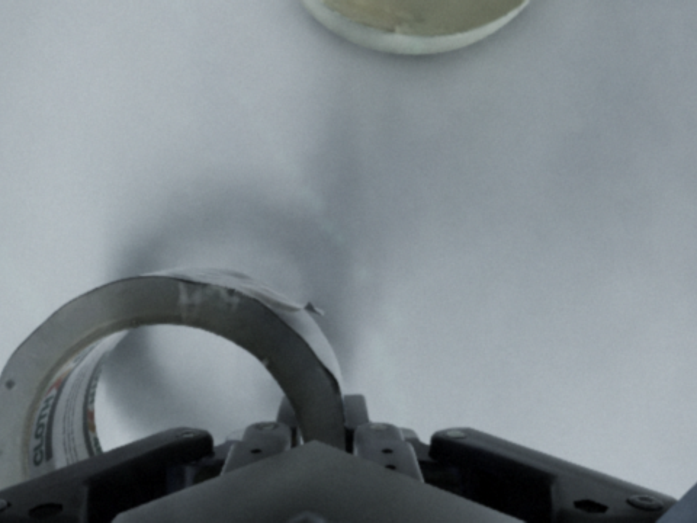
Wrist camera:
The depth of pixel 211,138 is 0.242 meters.
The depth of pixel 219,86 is 0.240 meters.
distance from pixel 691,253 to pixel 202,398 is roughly 0.202 meters
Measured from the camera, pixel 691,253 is 0.250 meters away.
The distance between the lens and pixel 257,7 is 0.238 meters.
